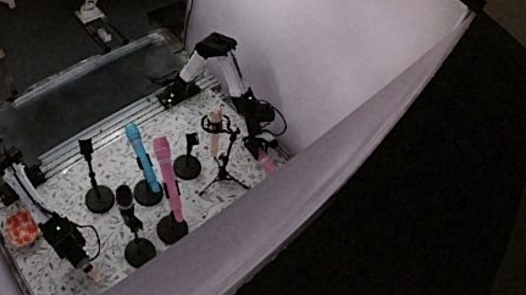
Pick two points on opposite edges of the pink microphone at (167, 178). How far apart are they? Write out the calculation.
True size ≈ 23.4 cm
Opposite edges: (159, 136), (177, 221)
Size in pixels = √((177 − 159)² + (221 − 136)²) = 87 px
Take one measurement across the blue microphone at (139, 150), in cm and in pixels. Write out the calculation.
True size ≈ 23.2 cm
Opposite edges: (129, 123), (154, 191)
Size in pixels = √((154 − 129)² + (191 − 123)²) = 72 px
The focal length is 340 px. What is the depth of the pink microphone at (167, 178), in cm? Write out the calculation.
Depth = focal length × true size ÷ size in pixels = 340 × 23.4 ÷ 87 = 91.4 cm
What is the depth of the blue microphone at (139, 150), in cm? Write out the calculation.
Depth = focal length × true size ÷ size in pixels = 340 × 23.2 ÷ 72 = 109.6 cm
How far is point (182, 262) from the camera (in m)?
0.282
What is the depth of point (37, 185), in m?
1.183
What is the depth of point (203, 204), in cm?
127.6
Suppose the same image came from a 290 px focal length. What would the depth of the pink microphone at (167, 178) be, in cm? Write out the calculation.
Depth = focal length × true size ÷ size in pixels = 290 × 23.4 ÷ 87 = 78.0 cm
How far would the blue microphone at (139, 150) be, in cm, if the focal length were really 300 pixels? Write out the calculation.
Depth = focal length × true size ÷ size in pixels = 300 × 23.2 ÷ 72 = 96.7 cm
